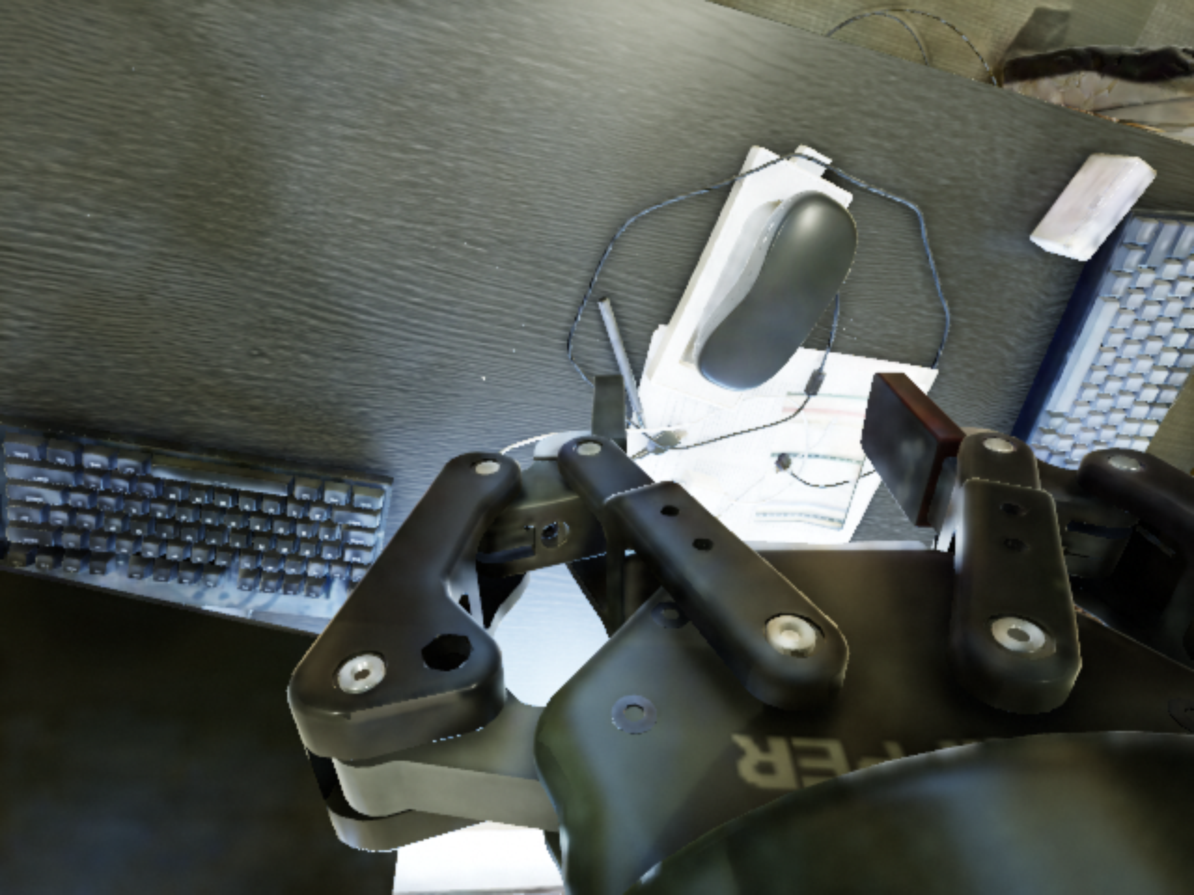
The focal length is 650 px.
The black rounded block @ <801, 271> — real length?
a) 10 cm
b) 17 cm
b)
How far is the black rounded block @ <801, 271> from me, looking through this camera?
a) 50 cm
b) 30 cm
a)
For the black rounded block @ <801, 271>, is its width over 10 cm?
a) No
b) Yes
a)
would the small box @ <1096, 219> be more than 4 cm across
a) Yes
b) No
a)
